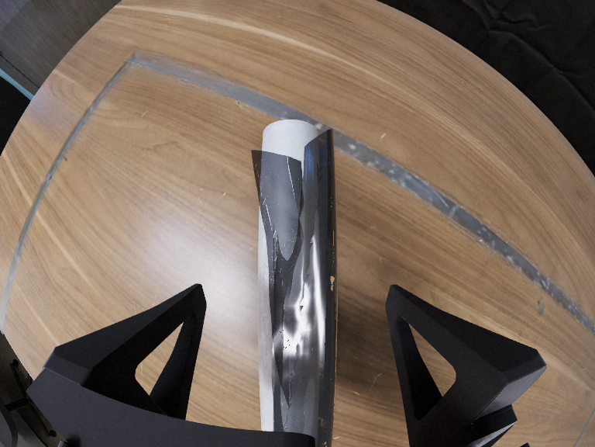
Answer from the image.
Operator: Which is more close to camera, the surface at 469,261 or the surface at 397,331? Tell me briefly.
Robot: Closer: the surface at 397,331
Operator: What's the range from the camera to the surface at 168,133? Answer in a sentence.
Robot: The depth is 228 mm.
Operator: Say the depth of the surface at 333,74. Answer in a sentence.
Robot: Its depth is about 242 mm.
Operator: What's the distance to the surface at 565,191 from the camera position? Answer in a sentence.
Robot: I'd estimate 228 mm.
